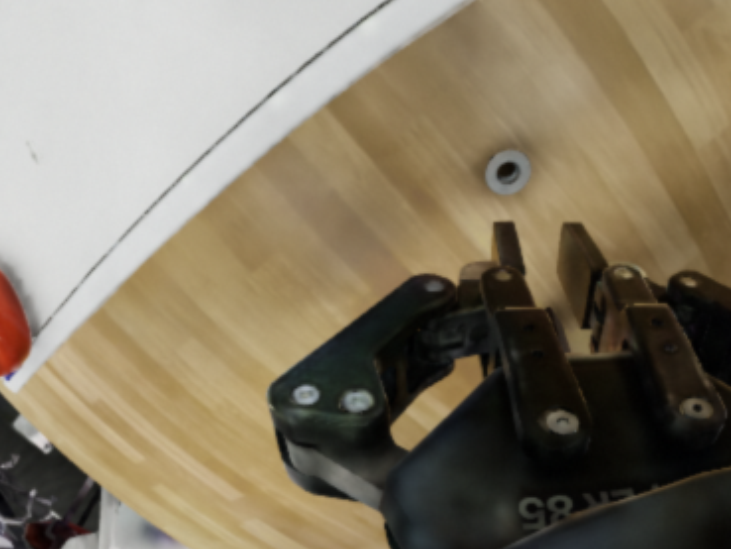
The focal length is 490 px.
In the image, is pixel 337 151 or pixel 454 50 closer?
pixel 454 50

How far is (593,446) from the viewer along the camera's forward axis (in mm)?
73

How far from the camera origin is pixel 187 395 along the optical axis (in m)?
0.373

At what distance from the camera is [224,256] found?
0.972ft

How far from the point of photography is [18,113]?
14.6 cm

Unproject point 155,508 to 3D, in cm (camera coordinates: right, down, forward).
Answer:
(-25.4, 28.2, 50.3)

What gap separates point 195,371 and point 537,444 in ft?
1.081

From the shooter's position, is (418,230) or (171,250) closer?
(418,230)

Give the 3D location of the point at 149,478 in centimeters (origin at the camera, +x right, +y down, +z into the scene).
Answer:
(-23.7, 22.4, 46.5)

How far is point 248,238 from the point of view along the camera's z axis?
28.6cm

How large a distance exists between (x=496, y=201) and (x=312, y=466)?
0.628ft

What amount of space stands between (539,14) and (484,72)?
4.0cm

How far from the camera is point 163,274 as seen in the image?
0.314 m

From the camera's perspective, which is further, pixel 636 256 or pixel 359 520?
pixel 359 520

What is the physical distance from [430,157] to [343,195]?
0.171 ft

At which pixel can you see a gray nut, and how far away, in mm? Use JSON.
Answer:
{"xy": [496, 185], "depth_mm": 229}

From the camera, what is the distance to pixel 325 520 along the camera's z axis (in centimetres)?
43.8

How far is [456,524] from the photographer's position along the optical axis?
0.066 m
